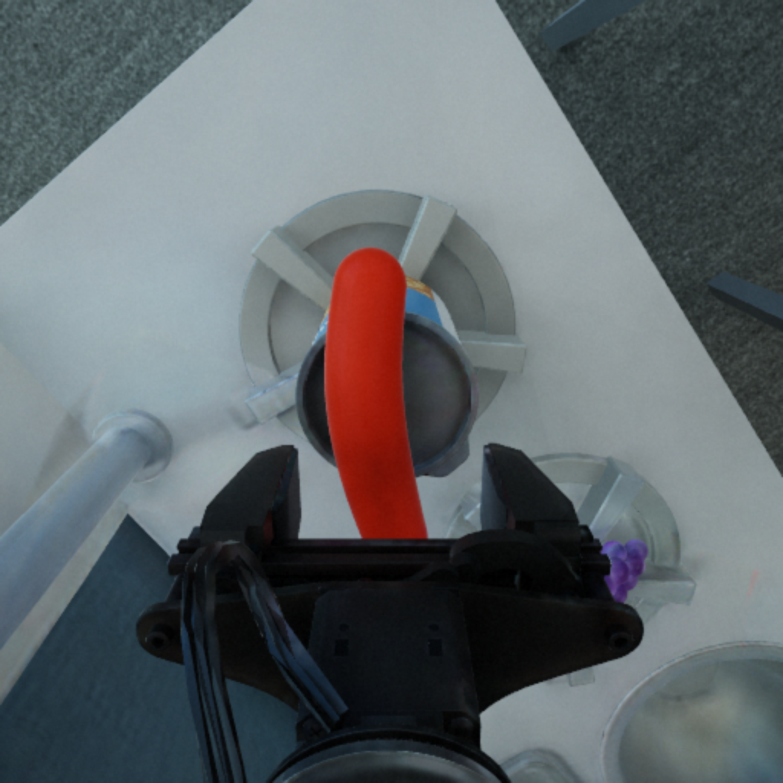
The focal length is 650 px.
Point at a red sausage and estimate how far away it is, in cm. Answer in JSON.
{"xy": [372, 338], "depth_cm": 19.2}
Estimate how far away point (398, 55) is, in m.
0.278
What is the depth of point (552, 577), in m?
0.137
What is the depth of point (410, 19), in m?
0.273
